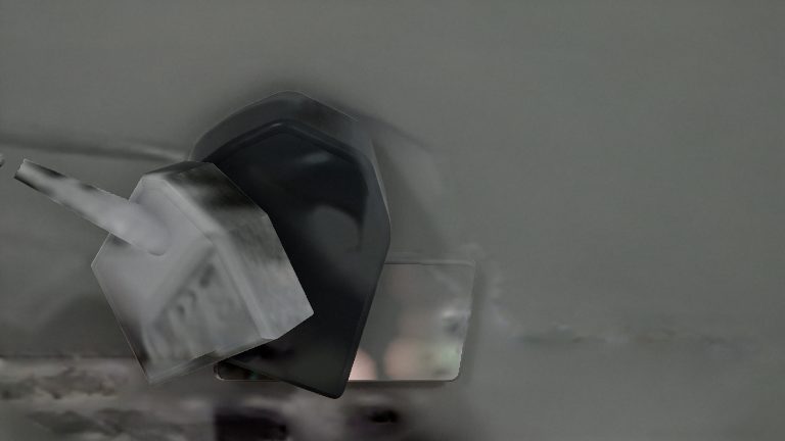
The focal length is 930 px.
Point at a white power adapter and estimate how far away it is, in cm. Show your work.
Pixel: (232, 283)
Edge pixels: (99, 282), (241, 190)
Size in pixels = √((241 - 99)² + (282 - 190)²) = 169 px
Real size ≈ 3.9 cm
Distance = focal length × real size / size in pixels = 930 × 3.9 / 169 = 21.5 cm
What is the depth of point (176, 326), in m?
0.21
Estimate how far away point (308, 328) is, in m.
0.25
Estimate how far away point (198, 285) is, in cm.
20.2
